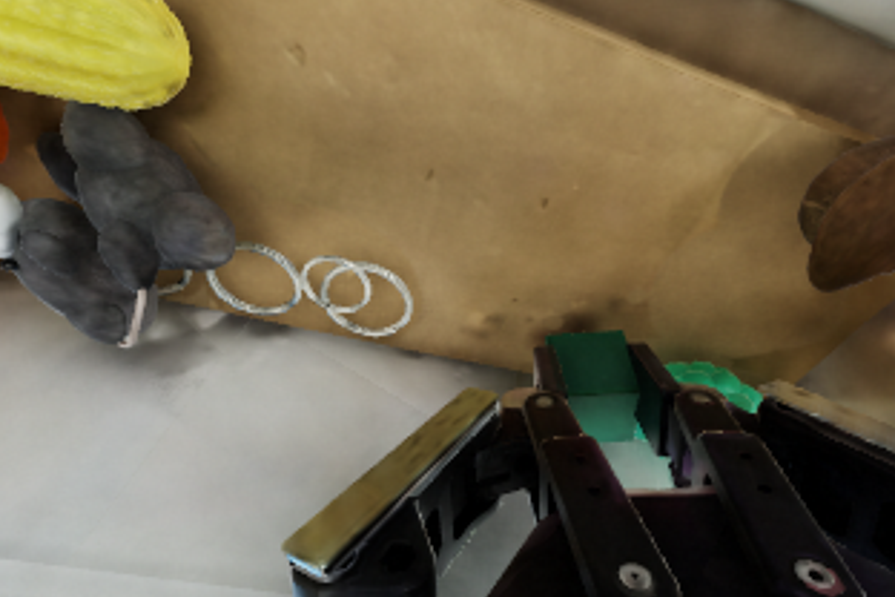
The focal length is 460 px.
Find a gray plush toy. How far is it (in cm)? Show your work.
Position in the image: (110, 150)
Edges: (23, 284), (176, 152)
Span in the image = √((176 − 23)² + (284 − 152)²) = 202 px
True span ≈ 5.0 cm
Distance from the camera = focal length × true span ÷ span in the image = 460 × 5.0 ÷ 202 = 11.4 cm
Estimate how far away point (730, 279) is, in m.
0.168
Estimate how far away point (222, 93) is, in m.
0.123
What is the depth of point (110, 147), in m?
0.112
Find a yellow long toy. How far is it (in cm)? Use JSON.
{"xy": [10, 27], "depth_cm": 8.8}
